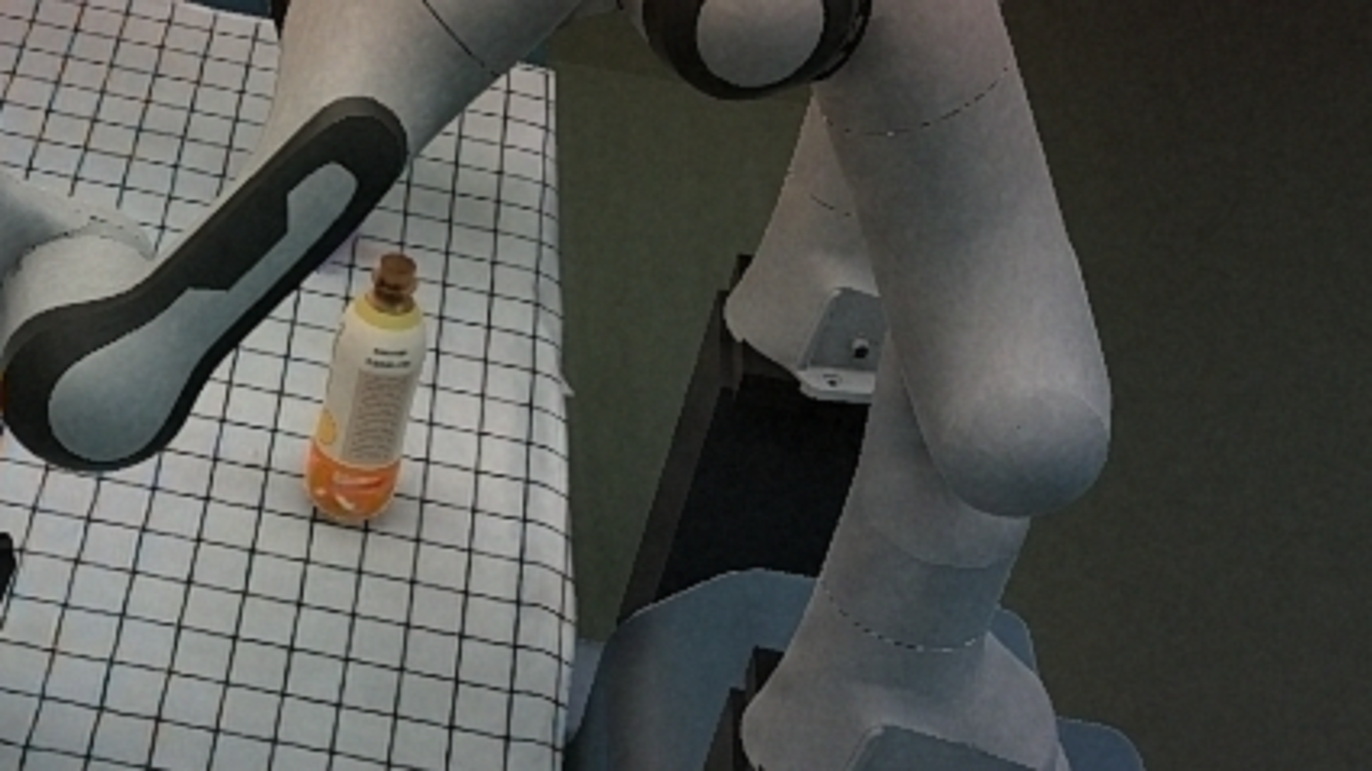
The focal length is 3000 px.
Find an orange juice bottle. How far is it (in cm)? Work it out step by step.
Location: (389, 317)
Edge pixels: (329, 377), (416, 396)
Size in the image = sqrt((416 - 329)^2 + (396 - 377)^2) = 89 px
Real size: about 6.1 cm
Distance from the camera = focal length * real size / size in the image = 3000 * 6.1 / 89 = 205.6 cm
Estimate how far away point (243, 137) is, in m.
2.494
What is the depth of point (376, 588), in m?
2.068
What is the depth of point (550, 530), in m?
2.157
